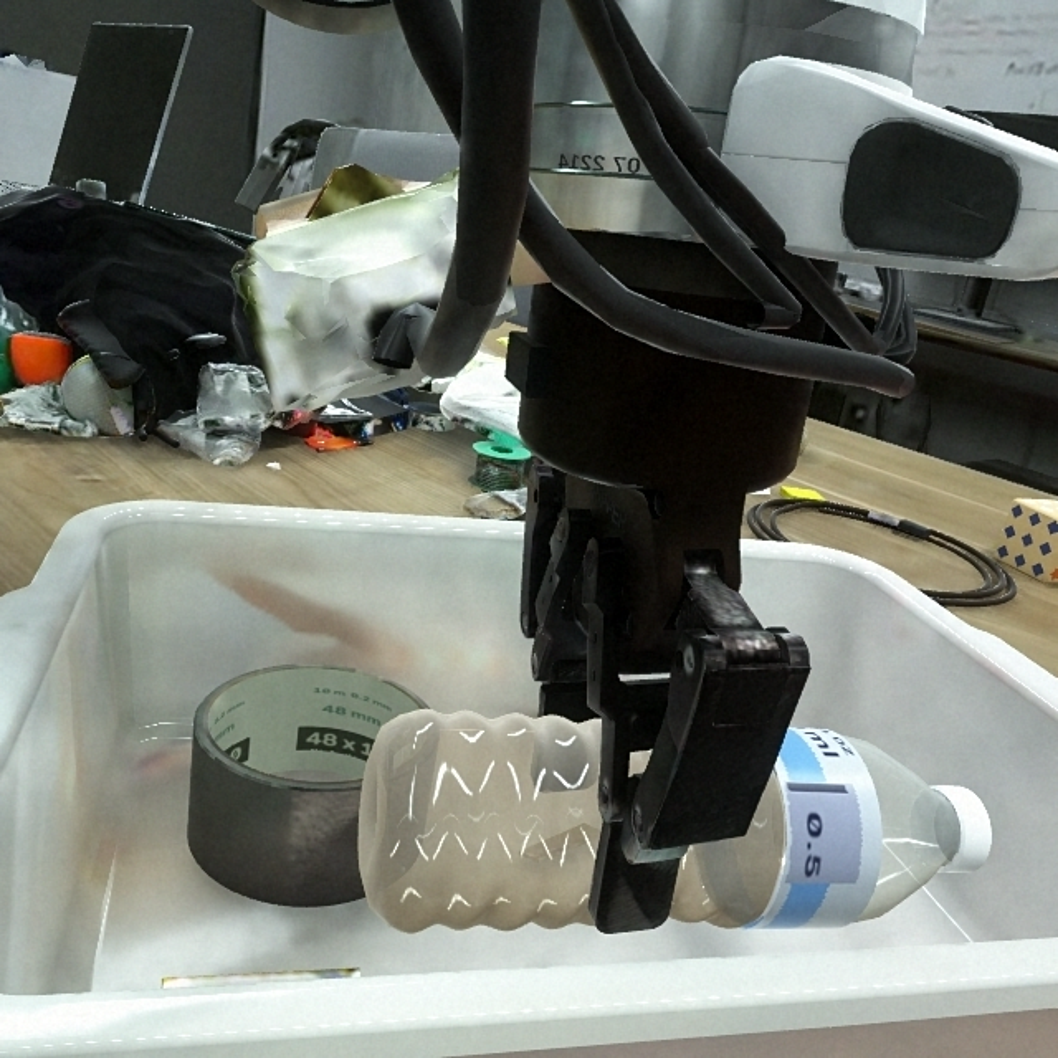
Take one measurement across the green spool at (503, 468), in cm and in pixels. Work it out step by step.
Real span ≈ 3.9 cm
Endpoints: (476, 464), (523, 471)
Span in the image = sqrt((523 - 476)^2 + (471 - 464)^2) = 48 px
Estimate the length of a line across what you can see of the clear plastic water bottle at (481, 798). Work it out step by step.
Real span ≈ 5.6 cm
Endpoints: (481, 714), (481, 925)
Span in the image = 925 - 714 = 211 px
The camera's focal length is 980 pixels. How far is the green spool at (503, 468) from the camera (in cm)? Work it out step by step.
Depth = focal length * real span / span in the image = 980 * 3.9 / 48 = 79.6 cm
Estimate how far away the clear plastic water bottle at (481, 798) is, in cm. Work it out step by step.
Depth = focal length * real span / span in the image = 980 * 5.6 / 211 = 26.0 cm
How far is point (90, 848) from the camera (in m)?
0.326
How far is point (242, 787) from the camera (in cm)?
31.0
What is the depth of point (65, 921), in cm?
29.2
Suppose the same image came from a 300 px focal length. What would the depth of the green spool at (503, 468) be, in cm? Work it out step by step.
Depth = focal length * real span / span in the image = 300 * 3.9 / 48 = 24.4 cm
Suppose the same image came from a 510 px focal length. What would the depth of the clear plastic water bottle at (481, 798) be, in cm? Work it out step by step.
Depth = focal length * real span / span in the image = 510 * 5.6 / 211 = 13.5 cm
